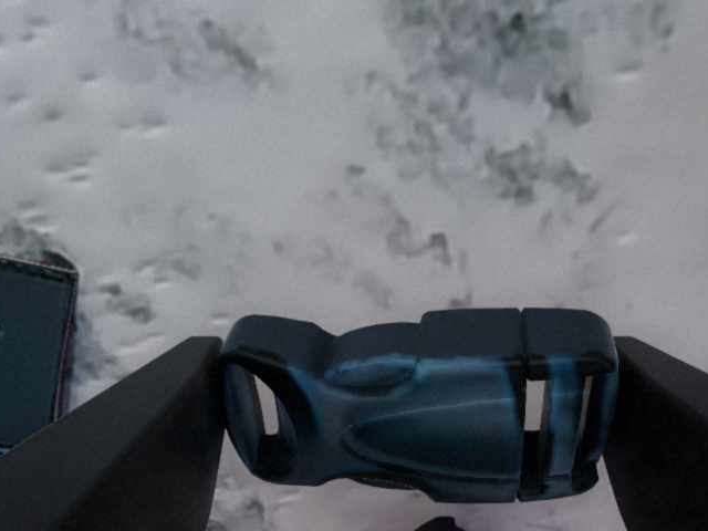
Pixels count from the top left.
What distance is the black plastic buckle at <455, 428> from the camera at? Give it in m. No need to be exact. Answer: 0.07
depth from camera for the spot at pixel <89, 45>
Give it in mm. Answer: 92
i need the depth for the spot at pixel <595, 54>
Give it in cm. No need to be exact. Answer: 9
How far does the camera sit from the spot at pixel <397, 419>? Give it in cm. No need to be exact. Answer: 7
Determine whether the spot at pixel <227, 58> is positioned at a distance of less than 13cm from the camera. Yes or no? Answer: yes
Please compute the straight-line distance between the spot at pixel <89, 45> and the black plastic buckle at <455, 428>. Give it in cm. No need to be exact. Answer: 7
